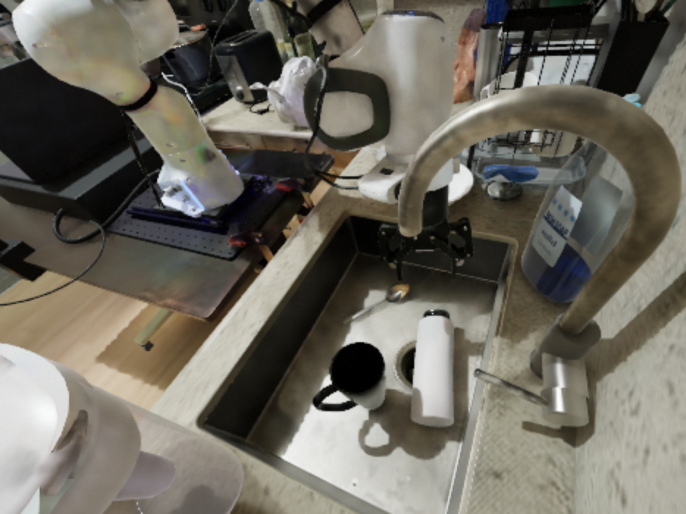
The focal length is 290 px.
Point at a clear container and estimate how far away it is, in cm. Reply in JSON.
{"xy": [153, 491], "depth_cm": 23.7}
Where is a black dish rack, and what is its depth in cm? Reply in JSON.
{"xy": [623, 50], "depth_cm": 39.8}
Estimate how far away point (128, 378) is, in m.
1.485
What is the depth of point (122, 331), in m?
1.675
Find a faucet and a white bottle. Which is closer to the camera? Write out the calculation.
Faucet: at (570, 103), depth ≈ 17.6 cm
White bottle: at (434, 337), depth ≈ 57.0 cm
Depths: 17.6 < 57.0
Closer: faucet
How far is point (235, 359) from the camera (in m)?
0.499
